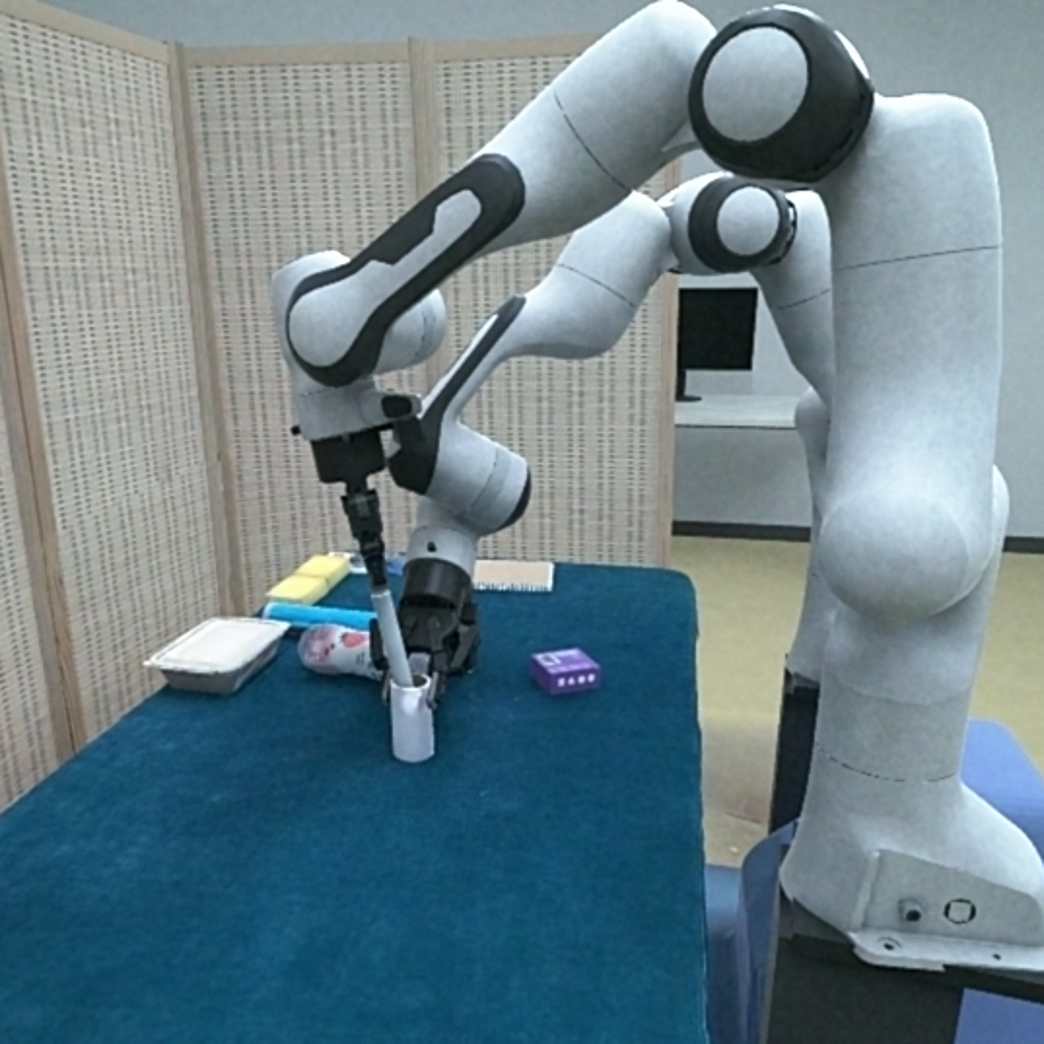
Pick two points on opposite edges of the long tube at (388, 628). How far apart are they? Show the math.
Real size: about 11.1 cm
Edge pixels: (380, 595), (404, 687)
Apparent size = sqrt((404 - 380)^2 + (687 - 595)^2) = 95 px
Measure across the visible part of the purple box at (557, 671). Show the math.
Real size: about 9.5 cm
Edge pixels: (530, 676), (598, 666)
Apparent size = sqrt((598 - 530)^2 + (676 - 666)^2) = 69 px
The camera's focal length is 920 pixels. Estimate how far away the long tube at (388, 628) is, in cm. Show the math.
Depth = focal length * real size / apparent size = 920 * 11.1 / 95 = 107.5 cm
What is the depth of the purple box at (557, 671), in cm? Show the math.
Depth = focal length * real size / apparent size = 920 * 9.5 / 69 = 126.7 cm
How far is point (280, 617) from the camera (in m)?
1.417
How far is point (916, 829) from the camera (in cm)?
72.1
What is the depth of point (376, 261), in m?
0.776
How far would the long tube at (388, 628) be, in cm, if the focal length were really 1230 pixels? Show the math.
Depth = focal length * real size / apparent size = 1230 * 11.1 / 95 = 143.7 cm
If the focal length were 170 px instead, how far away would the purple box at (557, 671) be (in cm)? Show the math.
Depth = focal length * real size / apparent size = 170 * 9.5 / 69 = 23.4 cm
